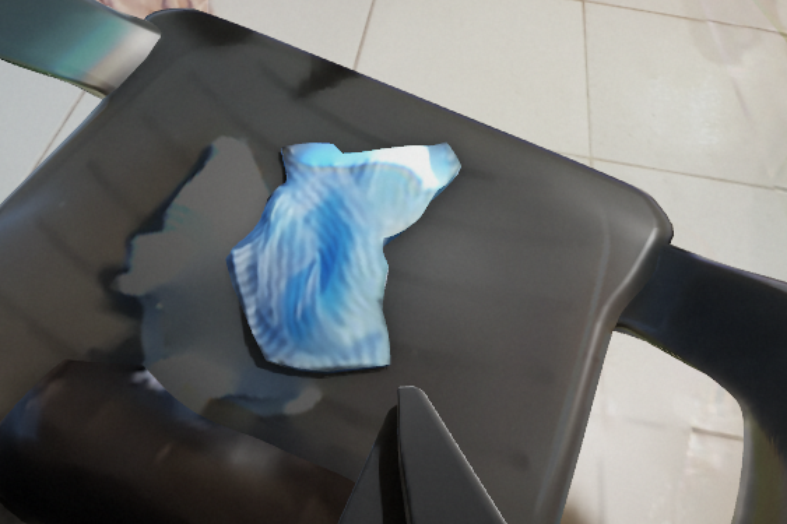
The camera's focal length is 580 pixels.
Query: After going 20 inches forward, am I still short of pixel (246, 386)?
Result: No.
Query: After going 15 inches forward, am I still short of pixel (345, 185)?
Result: No.
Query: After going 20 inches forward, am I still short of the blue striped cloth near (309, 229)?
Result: No.
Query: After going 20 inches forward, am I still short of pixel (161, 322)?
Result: No.
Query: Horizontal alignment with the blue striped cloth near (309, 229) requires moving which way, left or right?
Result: Left.
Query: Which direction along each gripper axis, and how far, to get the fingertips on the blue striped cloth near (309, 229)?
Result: Left by 2.0 inches; down by 3.6 inches; forward by 10.1 inches.
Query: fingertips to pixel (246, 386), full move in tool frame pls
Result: Left by 3.4 inches; down by 6.7 inches; forward by 8.3 inches.
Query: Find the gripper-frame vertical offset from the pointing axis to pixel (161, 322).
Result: Down by 5.5 inches.
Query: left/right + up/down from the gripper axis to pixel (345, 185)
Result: Left by 1.2 inches; down by 2.9 inches.
